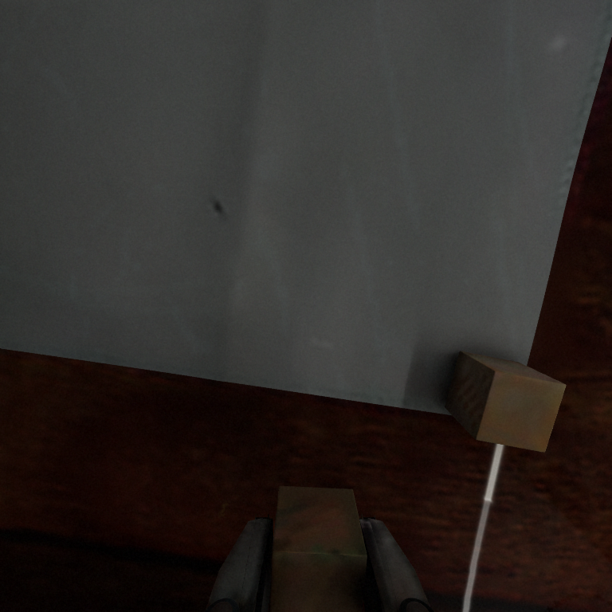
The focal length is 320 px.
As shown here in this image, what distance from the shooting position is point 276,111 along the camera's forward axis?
0.142 metres

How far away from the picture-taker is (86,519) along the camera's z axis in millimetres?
170

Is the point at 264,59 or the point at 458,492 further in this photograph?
the point at 458,492

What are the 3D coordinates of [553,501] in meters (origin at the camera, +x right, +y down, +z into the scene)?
(0.129, 0.102, 0.168)

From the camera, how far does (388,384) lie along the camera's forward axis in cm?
15.9

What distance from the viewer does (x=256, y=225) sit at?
0.488ft

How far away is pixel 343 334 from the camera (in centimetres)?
15.6

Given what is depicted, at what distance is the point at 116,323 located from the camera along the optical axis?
15.5cm

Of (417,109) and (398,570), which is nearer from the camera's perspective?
(398,570)

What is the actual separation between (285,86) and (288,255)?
73 mm

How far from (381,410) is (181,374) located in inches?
3.97

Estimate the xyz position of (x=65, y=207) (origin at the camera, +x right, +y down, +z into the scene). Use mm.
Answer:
(-110, -45, 148)

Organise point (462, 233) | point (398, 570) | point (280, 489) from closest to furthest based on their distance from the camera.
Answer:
1. point (398, 570)
2. point (280, 489)
3. point (462, 233)

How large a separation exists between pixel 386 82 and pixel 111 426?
0.208 metres

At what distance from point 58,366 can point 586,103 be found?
0.895 feet

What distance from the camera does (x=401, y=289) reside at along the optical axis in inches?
6.02

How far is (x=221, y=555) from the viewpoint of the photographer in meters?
0.172
